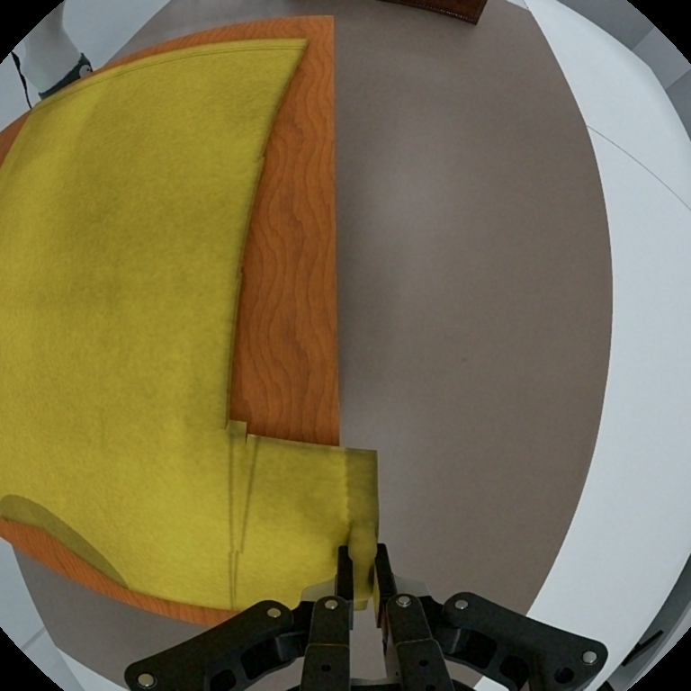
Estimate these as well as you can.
What is the depth value of the surface at column 314, row 283 in cm? Digits only. -> 14.1
Estimate depth: the surface at column 254, row 11. Give it in cm. Digits only. -> 26.7
depth of the surface at column 578, row 455
Give it in cm. Digits only. -> 25.0
What is the Euclidean distance between the surface at column 254, row 11 and the surface at column 578, row 455 in cm? Digits only. -> 77.4
camera to the surface at column 552, row 553 longer than camera to the surface at column 291, row 498? Yes or no? -> yes
